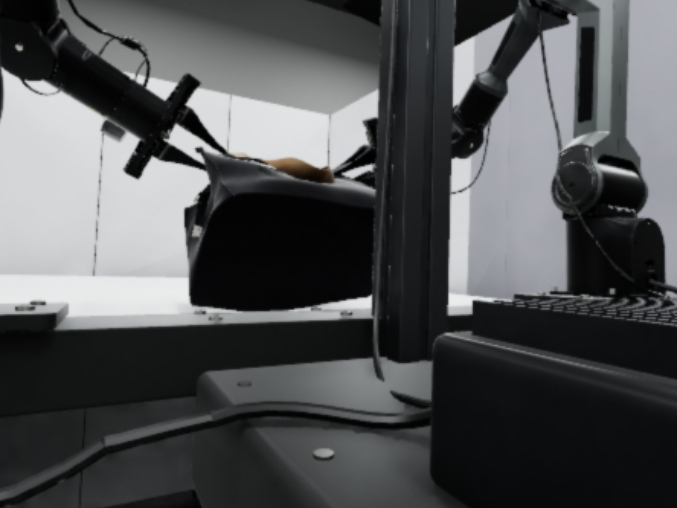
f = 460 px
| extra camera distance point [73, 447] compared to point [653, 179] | 685mm |
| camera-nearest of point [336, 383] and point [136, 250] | Point [336, 383] |
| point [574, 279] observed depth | 510mm |
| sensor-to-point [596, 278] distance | 488mm |
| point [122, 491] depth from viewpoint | 1505mm |
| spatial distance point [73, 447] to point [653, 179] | 1659mm |
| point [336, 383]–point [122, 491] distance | 1581mm |
